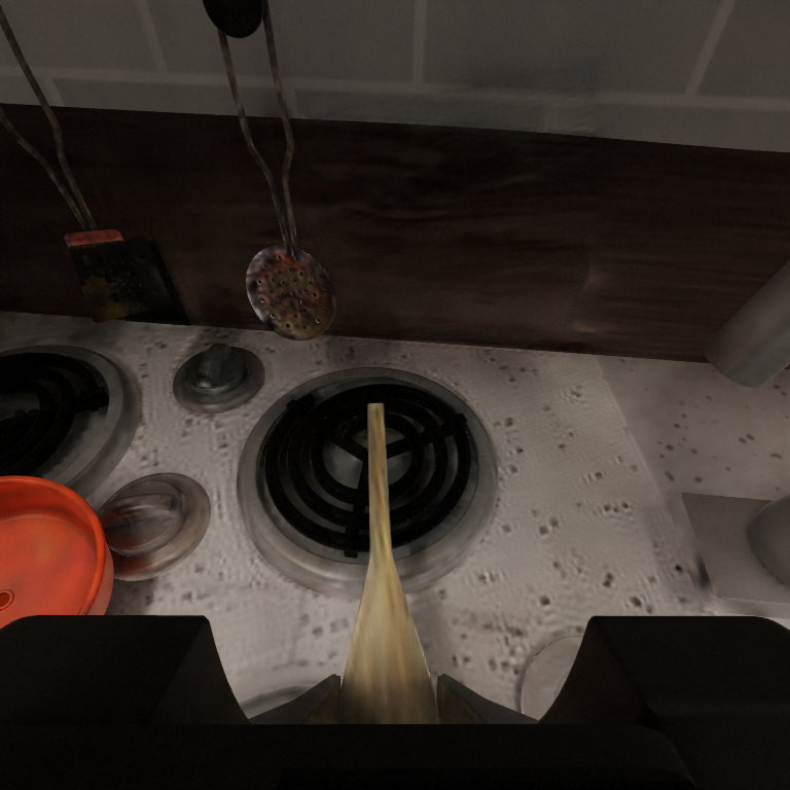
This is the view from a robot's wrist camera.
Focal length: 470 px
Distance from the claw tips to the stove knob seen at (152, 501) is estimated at 14 cm.
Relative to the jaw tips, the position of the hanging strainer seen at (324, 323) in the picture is higher.
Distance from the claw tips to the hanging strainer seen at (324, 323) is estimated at 15 cm.
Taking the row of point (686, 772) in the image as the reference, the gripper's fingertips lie above it.
